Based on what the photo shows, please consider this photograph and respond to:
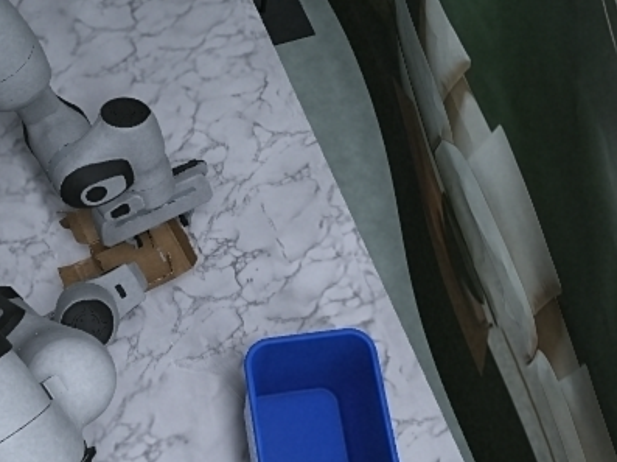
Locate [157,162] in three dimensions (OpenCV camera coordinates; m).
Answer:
(-0.227, -0.103, 1.330)

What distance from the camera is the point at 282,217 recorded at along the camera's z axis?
61.63 inches

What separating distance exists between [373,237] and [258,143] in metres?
0.843

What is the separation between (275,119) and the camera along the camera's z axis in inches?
64.74

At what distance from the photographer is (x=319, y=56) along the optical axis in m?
2.611

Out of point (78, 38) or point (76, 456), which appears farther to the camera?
point (78, 38)

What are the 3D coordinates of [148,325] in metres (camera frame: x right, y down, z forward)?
(-0.264, 0.157, 1.452)

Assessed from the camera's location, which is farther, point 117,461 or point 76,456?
point 117,461

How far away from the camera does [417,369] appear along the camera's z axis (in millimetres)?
1485

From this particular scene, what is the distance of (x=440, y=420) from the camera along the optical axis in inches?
57.27

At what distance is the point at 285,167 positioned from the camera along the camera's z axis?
160.6 cm

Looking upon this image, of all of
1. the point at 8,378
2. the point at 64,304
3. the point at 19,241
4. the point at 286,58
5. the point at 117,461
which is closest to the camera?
the point at 8,378

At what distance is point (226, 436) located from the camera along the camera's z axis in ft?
4.582

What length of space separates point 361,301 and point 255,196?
0.265 m

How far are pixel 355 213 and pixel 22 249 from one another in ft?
3.687

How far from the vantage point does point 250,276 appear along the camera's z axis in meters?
1.512

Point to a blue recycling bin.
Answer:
(341, 436)

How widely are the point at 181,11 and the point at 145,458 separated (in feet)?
2.786
